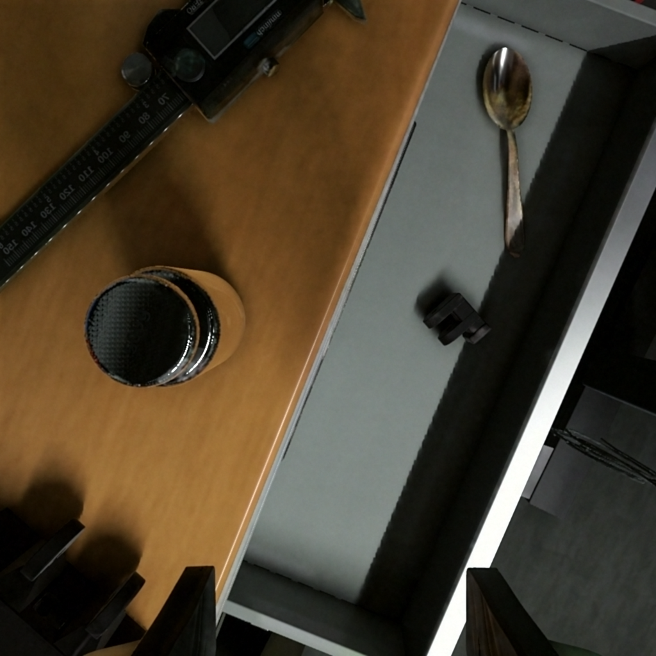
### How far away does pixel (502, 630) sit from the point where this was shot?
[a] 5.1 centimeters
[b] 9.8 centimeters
b

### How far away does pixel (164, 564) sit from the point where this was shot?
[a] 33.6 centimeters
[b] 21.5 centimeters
b

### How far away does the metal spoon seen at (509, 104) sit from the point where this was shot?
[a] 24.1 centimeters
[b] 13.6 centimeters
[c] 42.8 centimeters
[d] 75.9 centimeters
c

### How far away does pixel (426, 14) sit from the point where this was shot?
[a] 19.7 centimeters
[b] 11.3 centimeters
a

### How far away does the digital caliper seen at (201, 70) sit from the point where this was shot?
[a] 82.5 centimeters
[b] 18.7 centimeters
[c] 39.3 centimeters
b

